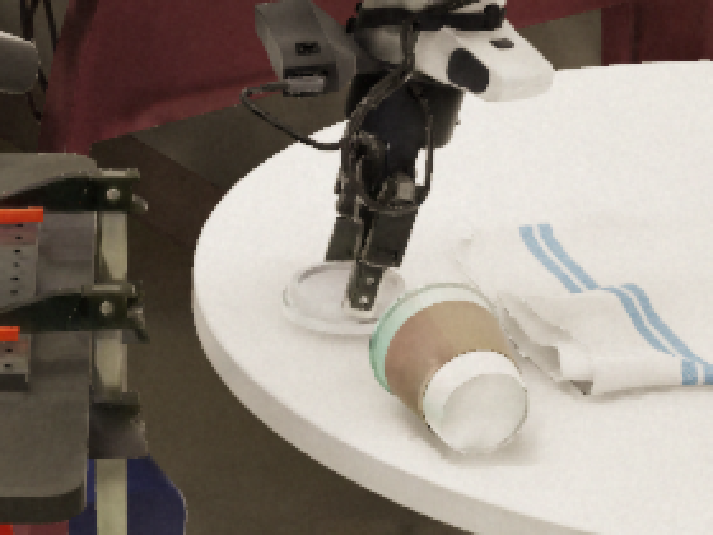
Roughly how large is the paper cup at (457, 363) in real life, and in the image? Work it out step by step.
Real size ≈ 11.5 cm
Endpoints: (394, 300), (521, 427)
Size in pixels = √((521 − 394)² + (427 − 300)²) = 180 px
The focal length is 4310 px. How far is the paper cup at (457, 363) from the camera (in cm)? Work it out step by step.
Distance from the camera = focal length × real size / size in pixels = 4310 × 11.5 / 180 = 275.4 cm
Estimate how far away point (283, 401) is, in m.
2.750
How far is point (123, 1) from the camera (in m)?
3.668
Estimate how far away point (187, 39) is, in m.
3.719
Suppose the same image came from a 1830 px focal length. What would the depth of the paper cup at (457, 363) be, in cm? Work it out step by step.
Distance from the camera = focal length × real size / size in pixels = 1830 × 11.5 / 180 = 116.9 cm
